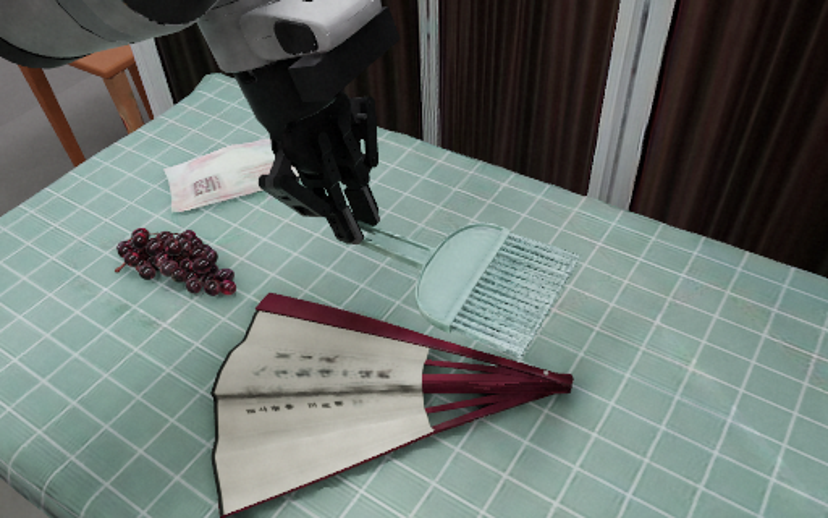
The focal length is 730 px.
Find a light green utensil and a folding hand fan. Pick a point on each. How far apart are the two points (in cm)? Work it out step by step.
Light green utensil: pixel (455, 290), depth ~ 58.3 cm
Folding hand fan: pixel (327, 368), depth ~ 68.1 cm
Difference in the image plane ~ 13.7 cm
Depth difference = 68.1 - 58.3 = 9.8 cm
Total distance = sqrt(difference in the image plane**2 + depth difference**2) = sqrt(13.7**2 + 9.8**2) = 16.8 cm
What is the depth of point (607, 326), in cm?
73.6
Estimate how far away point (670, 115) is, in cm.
90.4
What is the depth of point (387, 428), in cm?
64.8
